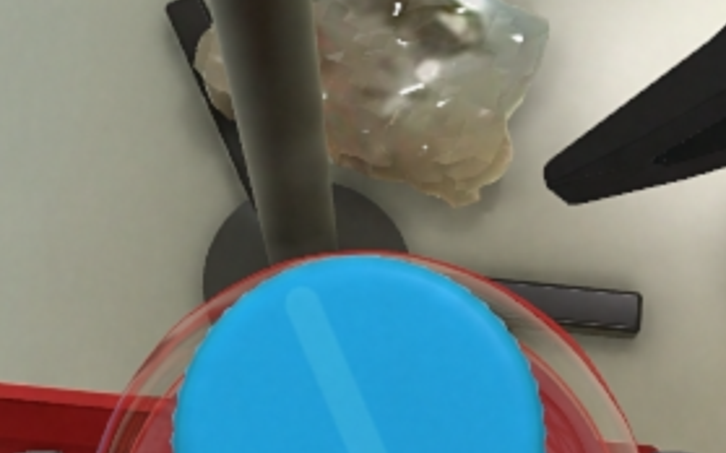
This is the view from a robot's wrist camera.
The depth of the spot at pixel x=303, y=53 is 709mm.
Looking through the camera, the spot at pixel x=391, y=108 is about 1066mm away.
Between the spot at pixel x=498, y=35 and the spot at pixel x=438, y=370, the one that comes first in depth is the spot at pixel x=438, y=370.
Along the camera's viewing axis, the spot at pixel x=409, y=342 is 147mm out.
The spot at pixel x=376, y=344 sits 147mm from the camera.
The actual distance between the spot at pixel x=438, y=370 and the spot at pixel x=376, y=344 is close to 5mm.
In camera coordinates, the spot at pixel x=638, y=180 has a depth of 275mm.
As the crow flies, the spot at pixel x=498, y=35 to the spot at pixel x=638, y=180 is 811mm.
